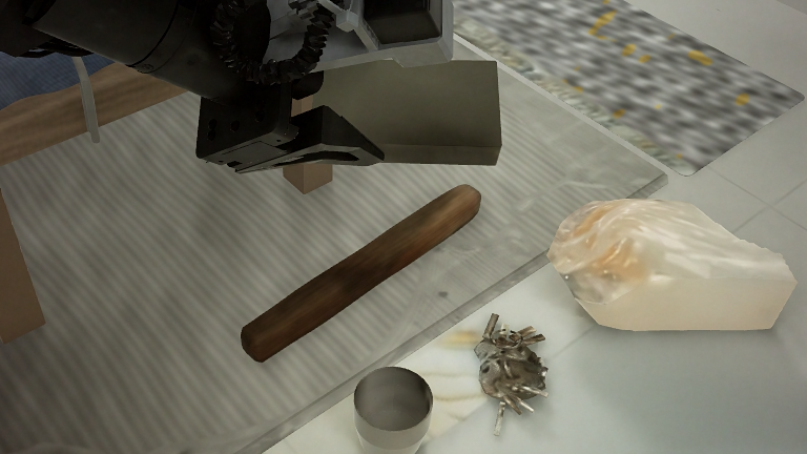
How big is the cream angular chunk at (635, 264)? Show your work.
Physical size: about 21.6 cm
Edges: (552, 264), (787, 264)
Size in the image = 787 - 552 = 235 px
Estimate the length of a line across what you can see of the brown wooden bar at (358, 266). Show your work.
Physical size: about 3.8 cm
Edges: (351, 254), (372, 287)
Size in the image = sqrt((372 - 351)^2 + (287 - 254)^2) = 39 px
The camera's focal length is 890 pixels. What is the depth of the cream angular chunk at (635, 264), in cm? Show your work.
Distance from the camera = focal length * physical size / size in the image = 890 * 21.6 / 235 = 81.8 cm
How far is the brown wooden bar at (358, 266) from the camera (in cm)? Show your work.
Distance from the camera = focal length * physical size / size in the image = 890 * 3.8 / 39 = 86.7 cm
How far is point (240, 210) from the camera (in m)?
0.94
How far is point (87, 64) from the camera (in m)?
0.67
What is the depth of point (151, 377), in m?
0.78
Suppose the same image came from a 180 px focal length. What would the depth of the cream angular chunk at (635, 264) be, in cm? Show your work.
Distance from the camera = focal length * physical size / size in the image = 180 * 21.6 / 235 = 16.5 cm
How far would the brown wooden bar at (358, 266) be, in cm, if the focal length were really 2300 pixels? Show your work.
Distance from the camera = focal length * physical size / size in the image = 2300 * 3.8 / 39 = 224.1 cm
